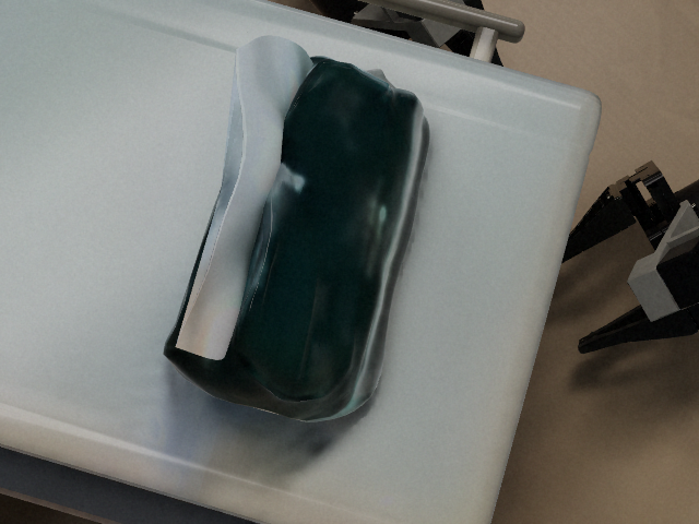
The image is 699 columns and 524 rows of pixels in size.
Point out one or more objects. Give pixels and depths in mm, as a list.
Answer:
- green tissue pack [307, 129]: 719 mm

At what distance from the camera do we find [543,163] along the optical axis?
0.80m

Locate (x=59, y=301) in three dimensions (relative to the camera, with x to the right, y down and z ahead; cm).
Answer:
(-14.2, 2.0, 78.1)

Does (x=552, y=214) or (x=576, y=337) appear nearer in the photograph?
(x=552, y=214)

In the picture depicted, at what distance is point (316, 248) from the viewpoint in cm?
71.5

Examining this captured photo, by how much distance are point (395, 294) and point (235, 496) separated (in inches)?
4.94

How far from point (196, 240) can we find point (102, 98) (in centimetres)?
8.8

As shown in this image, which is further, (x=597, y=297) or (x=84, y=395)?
(x=597, y=297)

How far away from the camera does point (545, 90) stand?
80.6 centimetres

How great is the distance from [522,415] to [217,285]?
0.43m

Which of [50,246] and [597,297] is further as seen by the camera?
[597,297]

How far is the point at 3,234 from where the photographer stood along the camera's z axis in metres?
0.79

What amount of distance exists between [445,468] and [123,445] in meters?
0.15

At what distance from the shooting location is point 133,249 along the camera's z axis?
786 millimetres

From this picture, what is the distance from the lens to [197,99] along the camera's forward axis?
2.631 ft

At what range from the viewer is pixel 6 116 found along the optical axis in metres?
0.80

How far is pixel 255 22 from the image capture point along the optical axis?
31.92 inches

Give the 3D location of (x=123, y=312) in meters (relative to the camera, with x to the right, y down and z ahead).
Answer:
(-0.111, 0.025, 0.780)
